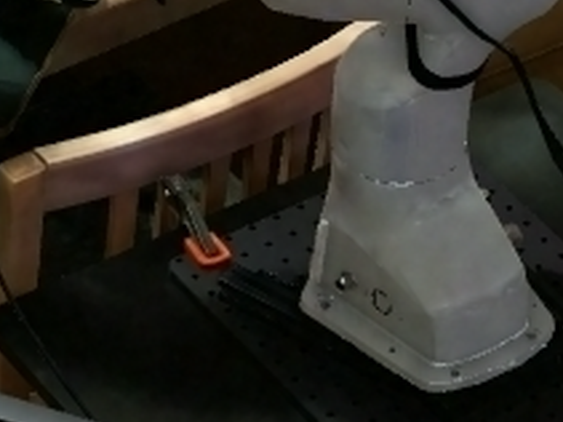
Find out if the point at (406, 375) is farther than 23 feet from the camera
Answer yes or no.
No.
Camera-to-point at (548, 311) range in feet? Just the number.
10
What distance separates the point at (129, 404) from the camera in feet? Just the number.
10
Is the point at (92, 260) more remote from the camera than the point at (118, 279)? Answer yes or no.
Yes.
